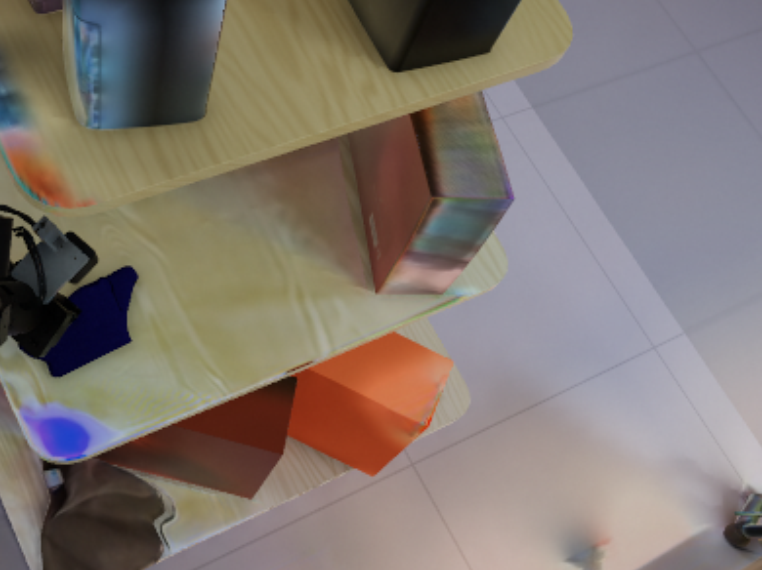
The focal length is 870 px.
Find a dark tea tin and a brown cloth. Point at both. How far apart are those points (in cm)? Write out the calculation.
Dark tea tin: pixel (161, 53), depth ≈ 67.2 cm
Brown cloth: pixel (84, 545), depth ≈ 129.1 cm
Gap in the image plane ≈ 54.2 cm
Depth gap = 129.1 − 67.2 = 61.9 cm
Distance = √(gap in the image plane² + depth gap²) = √(54.2² + 61.9²) = 82.3 cm
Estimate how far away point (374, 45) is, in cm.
83.6
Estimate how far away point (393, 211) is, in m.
1.081
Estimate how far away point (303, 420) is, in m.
1.365
